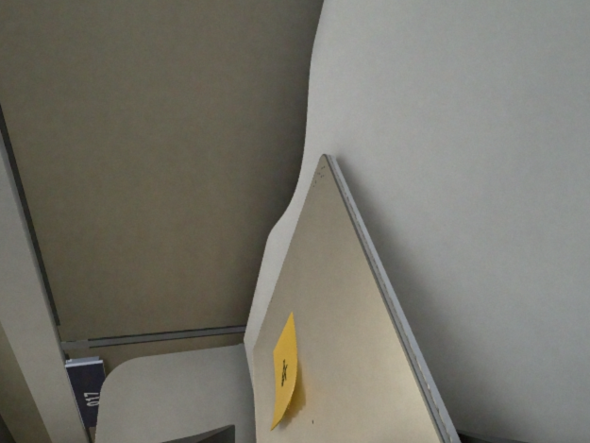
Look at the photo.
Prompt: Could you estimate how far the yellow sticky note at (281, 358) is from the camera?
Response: ~30.1 centimetres

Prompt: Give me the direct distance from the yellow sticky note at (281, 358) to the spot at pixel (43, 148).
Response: ~30.8 centimetres

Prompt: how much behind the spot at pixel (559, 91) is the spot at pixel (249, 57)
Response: ~22.3 centimetres

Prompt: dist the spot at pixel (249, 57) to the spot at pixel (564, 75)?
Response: ~28.5 centimetres

